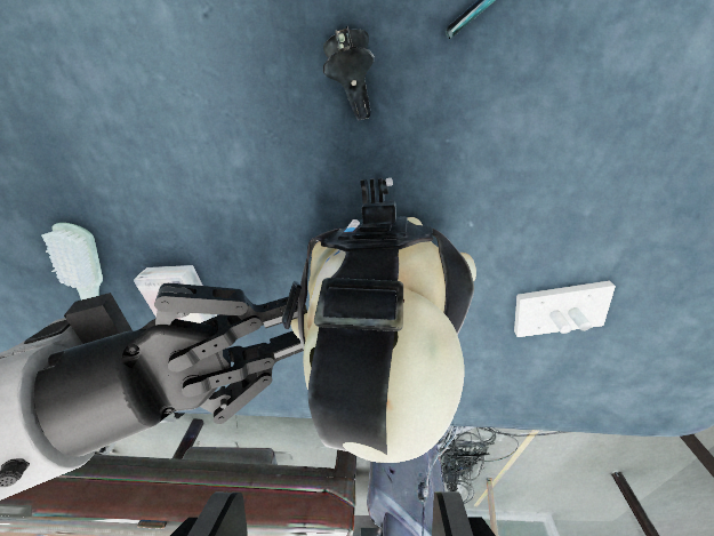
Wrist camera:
**Question:** Can you tell if the black staple remover seen at (x=343, y=65) is closer to the camera than the white flat board seen at (x=538, y=306)? Return a boolean.
**Answer:** True

**Question:** In this picture, how far from the camera is the black head strap seen at (x=354, y=400)?
**Answer:** It's roughly 4.9in from the lens.

**Question:** Measure the straight-line distance from the white flat board seen at (x=538, y=306) to the black staple remover seen at (x=343, y=65).
**Answer:** Looks like 12.0in.

**Question:** Next: depth of pixel (x=170, y=165) minus depth of pixel (x=554, y=18).
**Answer:** Roughly 3.0in farther from the camera.

**Question:** Which one is more distant from the lens: the light green brush seen at (x=73, y=260) or pixel (x=211, y=146)?
**Answer:** The light green brush seen at (x=73, y=260).

